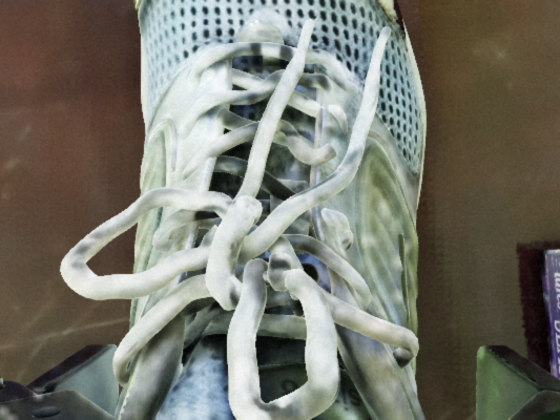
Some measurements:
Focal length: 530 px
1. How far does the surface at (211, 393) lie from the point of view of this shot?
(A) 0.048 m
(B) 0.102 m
B
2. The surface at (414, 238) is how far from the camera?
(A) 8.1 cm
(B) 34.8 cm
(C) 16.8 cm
C
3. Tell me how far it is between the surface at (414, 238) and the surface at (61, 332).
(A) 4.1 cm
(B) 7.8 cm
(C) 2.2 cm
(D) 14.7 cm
D
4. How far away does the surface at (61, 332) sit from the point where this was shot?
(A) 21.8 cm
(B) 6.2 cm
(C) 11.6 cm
A
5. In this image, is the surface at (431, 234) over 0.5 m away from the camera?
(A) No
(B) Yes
A
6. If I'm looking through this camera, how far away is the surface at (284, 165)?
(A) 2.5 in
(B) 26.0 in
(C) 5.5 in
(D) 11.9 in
C
